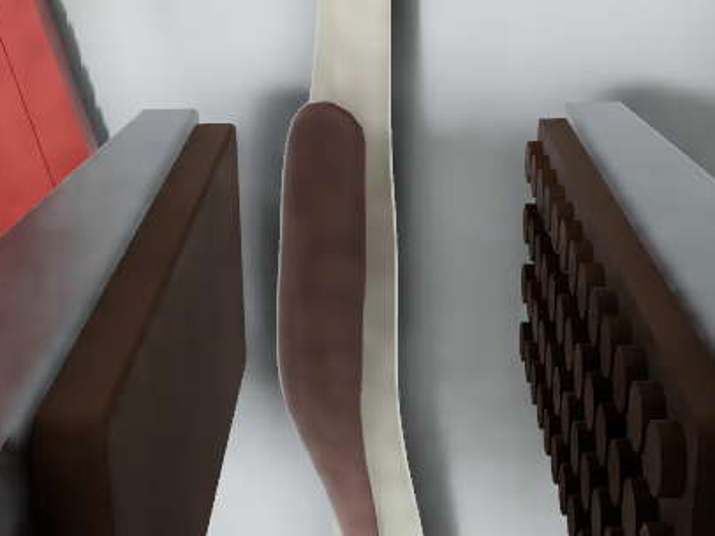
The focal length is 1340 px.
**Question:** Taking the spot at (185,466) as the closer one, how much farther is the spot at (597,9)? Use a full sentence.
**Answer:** The front-to-back separation from the spot at (185,466) back to the spot at (597,9) is 4.6 cm.

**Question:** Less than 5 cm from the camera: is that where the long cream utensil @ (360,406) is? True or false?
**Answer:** False.

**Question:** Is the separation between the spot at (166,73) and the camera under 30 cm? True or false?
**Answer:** True.

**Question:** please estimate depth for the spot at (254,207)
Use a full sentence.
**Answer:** Along the camera's viewing axis, the spot at (254,207) is 12.6 cm out.

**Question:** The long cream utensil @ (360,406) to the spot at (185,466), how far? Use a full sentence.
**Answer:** Taking depth into account, the long cream utensil @ (360,406) and the spot at (185,466) are 4.7 cm apart.

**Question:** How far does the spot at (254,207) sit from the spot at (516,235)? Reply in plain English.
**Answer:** Straight-line distance, the spot at (516,235) to the spot at (254,207): 2.5 cm.

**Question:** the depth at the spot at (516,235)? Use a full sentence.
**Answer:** From the lens, the spot at (516,235) is about 12.7 cm away.

